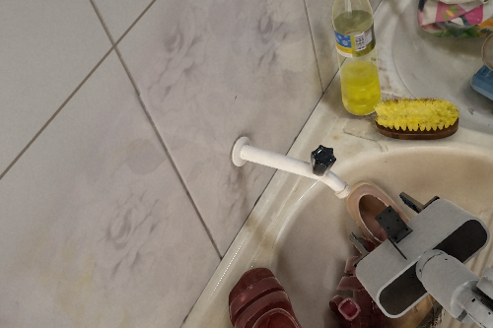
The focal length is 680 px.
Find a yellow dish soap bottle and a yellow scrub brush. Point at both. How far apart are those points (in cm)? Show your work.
Yellow dish soap bottle: pixel (349, 48), depth ≈ 96.7 cm
Yellow scrub brush: pixel (446, 117), depth ≈ 99.4 cm
Offset across the image ≈ 17.4 cm
Depth offset = 99.4 - 96.7 = 2.7 cm
Straight-line distance = √(offset across the image² + depth offset²) = √(17.4² + 2.7²) = 17.6 cm
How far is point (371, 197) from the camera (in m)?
1.035
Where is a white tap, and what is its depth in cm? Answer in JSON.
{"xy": [239, 151], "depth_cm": 86.7}
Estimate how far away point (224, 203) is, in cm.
88.0
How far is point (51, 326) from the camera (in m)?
0.642
